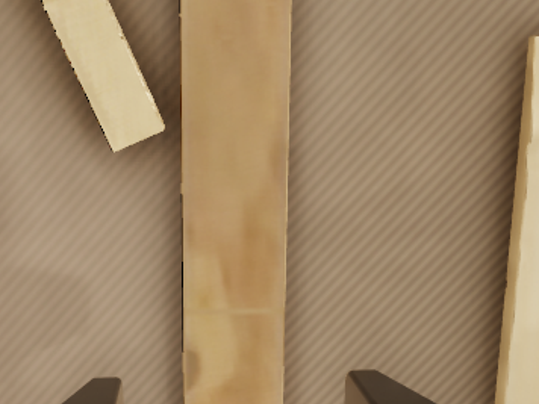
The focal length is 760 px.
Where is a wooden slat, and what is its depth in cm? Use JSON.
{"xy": [239, 332], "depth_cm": 14.1}
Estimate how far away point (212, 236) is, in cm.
13.7
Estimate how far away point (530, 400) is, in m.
0.143
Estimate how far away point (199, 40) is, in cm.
13.0
